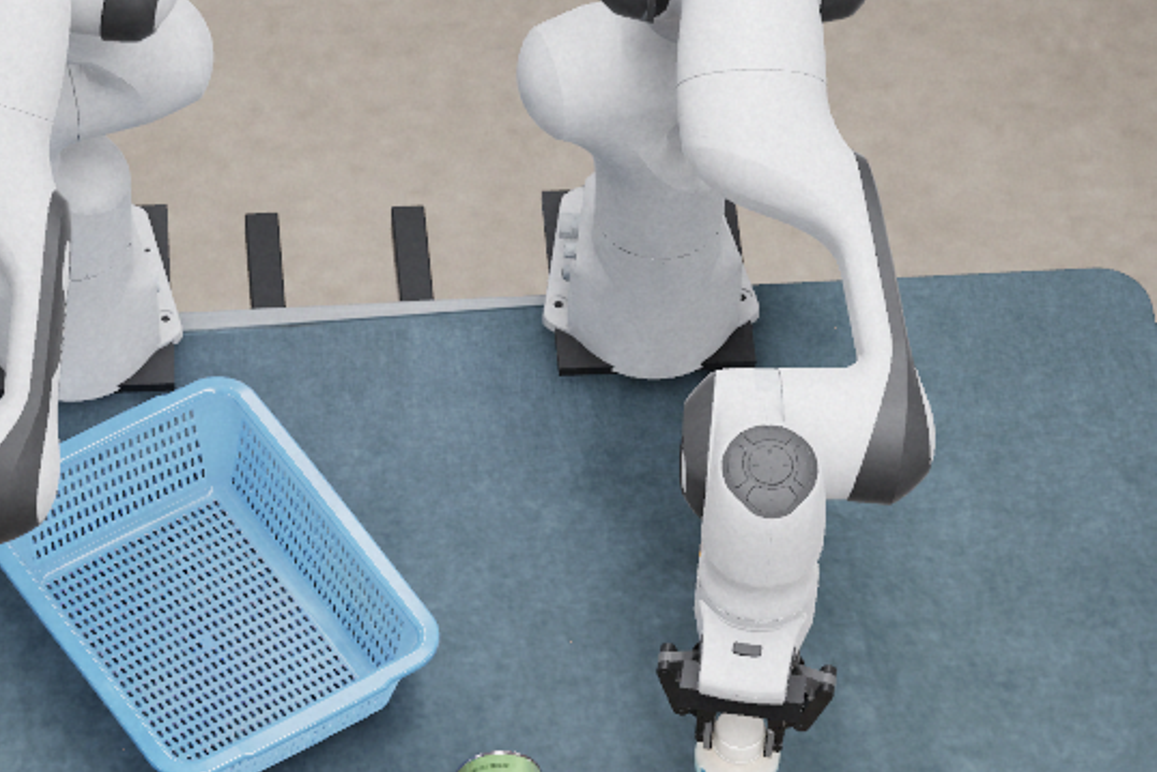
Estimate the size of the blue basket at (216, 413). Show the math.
Real size ≈ 33.6 cm
Opposite edges: (91, 428), (327, 737)
Apparent size = √((327 - 91)² + (737 - 428)²) = 389 px
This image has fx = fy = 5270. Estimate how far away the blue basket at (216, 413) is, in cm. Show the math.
Depth = focal length · real size / apparent size = 5270 · 33.6 / 389 = 455.2 cm
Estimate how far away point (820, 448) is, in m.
3.806
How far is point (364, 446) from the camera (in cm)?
449.1
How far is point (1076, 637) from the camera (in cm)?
438.7
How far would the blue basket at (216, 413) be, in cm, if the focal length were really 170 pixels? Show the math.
Depth = focal length · real size / apparent size = 170 · 33.6 / 389 = 14.7 cm
